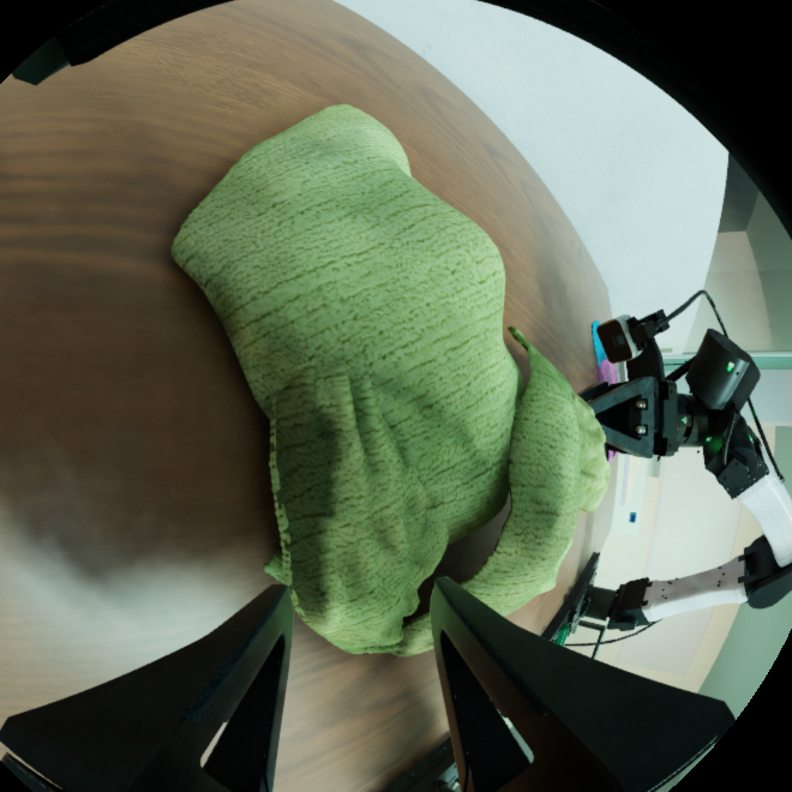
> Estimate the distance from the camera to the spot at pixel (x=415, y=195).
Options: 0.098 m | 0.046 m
0.098 m
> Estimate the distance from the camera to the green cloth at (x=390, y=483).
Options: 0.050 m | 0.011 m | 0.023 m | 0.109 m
0.109 m
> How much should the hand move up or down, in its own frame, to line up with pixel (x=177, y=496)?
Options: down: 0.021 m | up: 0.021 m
up: 0.021 m
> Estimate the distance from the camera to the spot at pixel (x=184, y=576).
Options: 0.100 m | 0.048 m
0.100 m
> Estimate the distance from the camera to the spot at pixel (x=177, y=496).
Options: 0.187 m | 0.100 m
0.100 m
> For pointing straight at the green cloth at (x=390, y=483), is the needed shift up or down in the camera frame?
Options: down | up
up
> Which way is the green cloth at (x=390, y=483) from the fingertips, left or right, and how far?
Right: 0.010 m.
